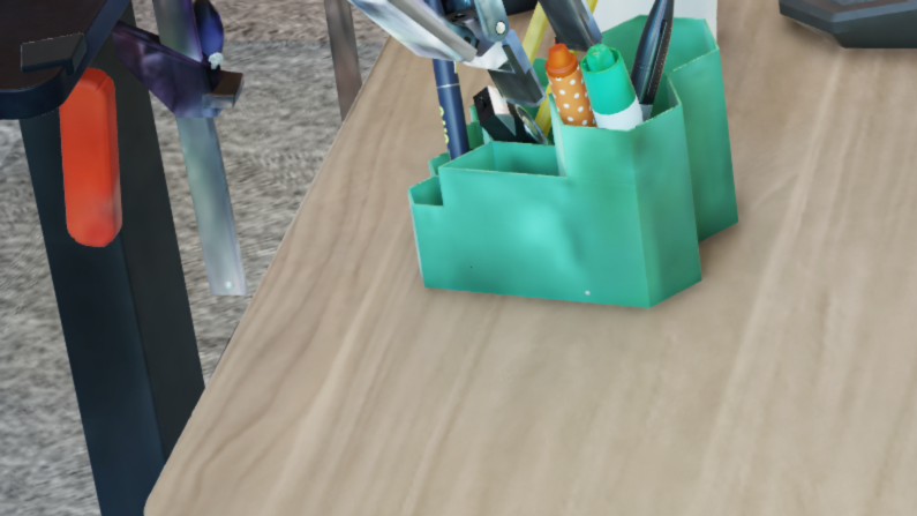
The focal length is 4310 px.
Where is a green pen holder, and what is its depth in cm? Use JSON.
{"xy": [558, 202], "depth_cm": 181.8}
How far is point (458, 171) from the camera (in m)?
1.827
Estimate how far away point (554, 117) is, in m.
1.817
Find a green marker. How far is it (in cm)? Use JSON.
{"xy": [634, 117], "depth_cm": 179.1}
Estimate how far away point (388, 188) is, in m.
1.948
